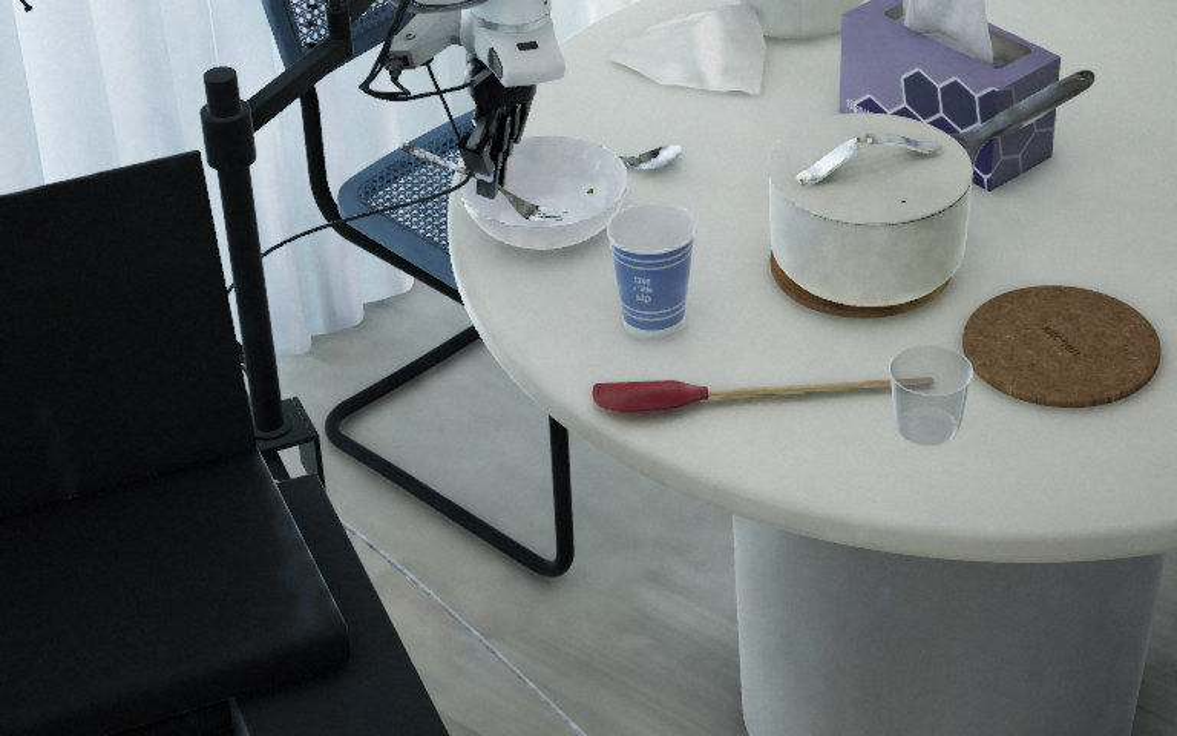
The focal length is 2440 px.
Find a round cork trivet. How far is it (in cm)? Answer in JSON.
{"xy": [1058, 354], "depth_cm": 235.3}
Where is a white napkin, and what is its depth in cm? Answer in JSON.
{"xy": [711, 54], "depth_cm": 281.8}
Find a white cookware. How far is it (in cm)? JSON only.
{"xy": [829, 175], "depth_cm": 240.4}
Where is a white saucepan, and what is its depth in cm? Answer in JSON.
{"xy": [865, 261], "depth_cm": 236.7}
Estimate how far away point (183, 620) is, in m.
1.904
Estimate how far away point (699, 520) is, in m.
3.382
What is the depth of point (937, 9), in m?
2.620
